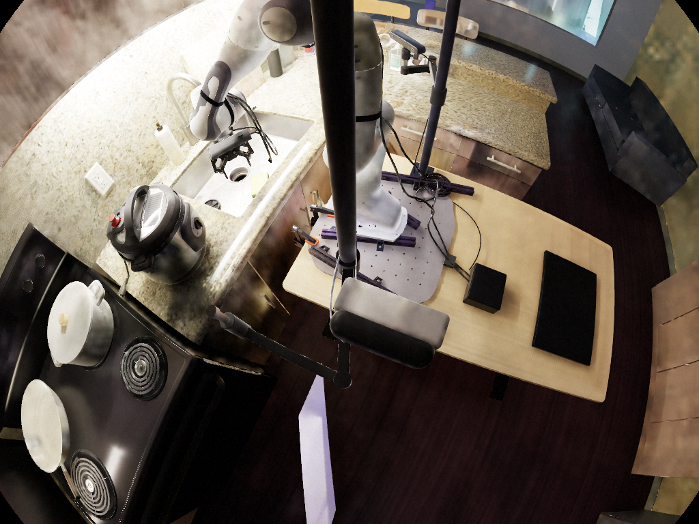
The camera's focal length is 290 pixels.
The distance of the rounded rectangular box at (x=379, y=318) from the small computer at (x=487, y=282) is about 54.1 centimeters.
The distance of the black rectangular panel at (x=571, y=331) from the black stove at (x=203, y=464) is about 141.1 centimeters.
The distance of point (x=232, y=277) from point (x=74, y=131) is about 74.4 centimeters.
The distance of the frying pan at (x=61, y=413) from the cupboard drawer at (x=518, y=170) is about 190.0 centimeters.
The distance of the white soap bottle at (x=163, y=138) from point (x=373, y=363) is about 144.4 centimeters.
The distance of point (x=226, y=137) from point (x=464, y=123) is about 93.1 centimeters.
